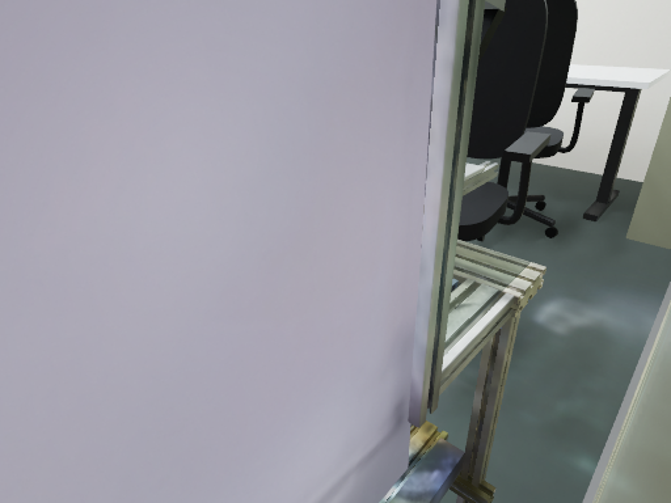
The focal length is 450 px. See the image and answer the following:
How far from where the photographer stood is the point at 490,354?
59.5cm

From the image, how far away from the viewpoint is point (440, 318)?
0.326 m

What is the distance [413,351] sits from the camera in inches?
13.02

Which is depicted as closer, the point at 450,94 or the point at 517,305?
the point at 450,94

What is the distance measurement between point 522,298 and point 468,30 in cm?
36.5

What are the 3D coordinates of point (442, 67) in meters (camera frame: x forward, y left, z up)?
(0.238, -0.056, 0.097)

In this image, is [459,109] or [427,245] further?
[427,245]

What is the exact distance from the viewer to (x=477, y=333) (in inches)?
18.15

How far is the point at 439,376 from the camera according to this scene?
0.357m

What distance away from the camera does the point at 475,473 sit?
68.8 cm

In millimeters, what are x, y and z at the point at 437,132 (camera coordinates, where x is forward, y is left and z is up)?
(254, -57, 66)

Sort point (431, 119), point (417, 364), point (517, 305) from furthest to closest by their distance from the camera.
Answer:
point (517, 305), point (417, 364), point (431, 119)

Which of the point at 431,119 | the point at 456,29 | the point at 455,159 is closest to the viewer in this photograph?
the point at 456,29

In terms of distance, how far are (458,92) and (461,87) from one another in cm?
1.5

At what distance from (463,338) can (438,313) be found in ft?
0.461

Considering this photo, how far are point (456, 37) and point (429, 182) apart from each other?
79mm

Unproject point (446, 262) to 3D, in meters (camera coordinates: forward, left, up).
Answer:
(0.305, -0.075, -0.007)

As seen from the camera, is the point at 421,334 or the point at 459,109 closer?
the point at 459,109

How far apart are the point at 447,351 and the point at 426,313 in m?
0.161

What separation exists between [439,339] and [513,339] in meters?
0.290

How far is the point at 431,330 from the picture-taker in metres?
0.317

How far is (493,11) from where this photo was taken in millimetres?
889

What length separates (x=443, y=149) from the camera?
0.255 m
